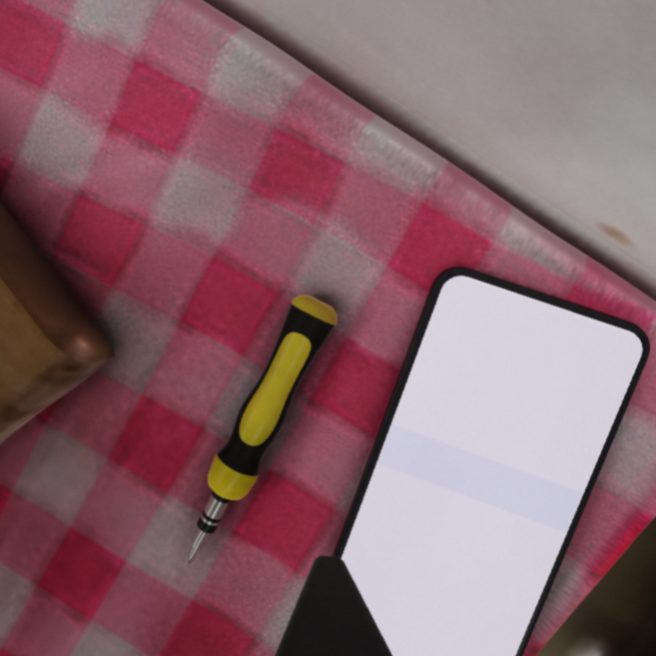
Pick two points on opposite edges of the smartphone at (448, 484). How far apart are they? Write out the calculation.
Actual span ≈ 7.9 cm
Edges: (368, 454), (573, 533)
Apparent span = √((573 − 368)² + (533 − 454)²) = 220 px
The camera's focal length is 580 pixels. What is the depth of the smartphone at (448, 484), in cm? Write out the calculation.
Distance from the camera = focal length × actual span / apparent span = 580 × 7.9 / 220 = 20.8 cm
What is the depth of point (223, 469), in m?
0.214
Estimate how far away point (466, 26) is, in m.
0.132
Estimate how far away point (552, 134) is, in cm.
15.5
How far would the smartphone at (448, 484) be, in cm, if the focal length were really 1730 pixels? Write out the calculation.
Distance from the camera = focal length × actual span / apparent span = 1730 × 7.9 / 220 = 62.1 cm
